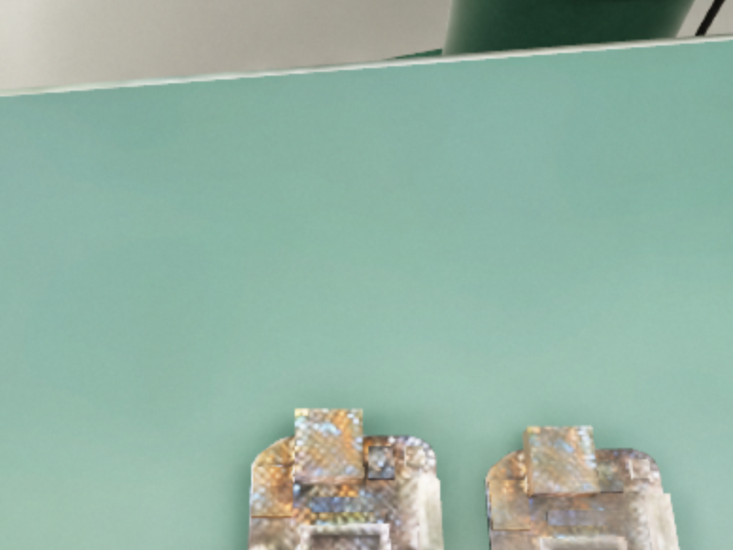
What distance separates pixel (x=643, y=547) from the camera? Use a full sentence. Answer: From where the picture was taken, pixel (x=643, y=547) is about 181mm away.
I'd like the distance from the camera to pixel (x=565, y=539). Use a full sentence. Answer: The camera is separated from pixel (x=565, y=539) by 179mm.
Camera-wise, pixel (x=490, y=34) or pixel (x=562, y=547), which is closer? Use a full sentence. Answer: Of pixel (x=562, y=547) and pixel (x=490, y=34), the one nearer the lens is pixel (x=562, y=547).
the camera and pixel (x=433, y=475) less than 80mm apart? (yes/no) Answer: no
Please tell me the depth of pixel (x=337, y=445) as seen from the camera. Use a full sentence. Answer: In this image, the depth of pixel (x=337, y=445) is roughly 173mm.
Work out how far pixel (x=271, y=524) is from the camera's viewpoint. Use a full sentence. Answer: From the lens, pixel (x=271, y=524) is about 170mm away.
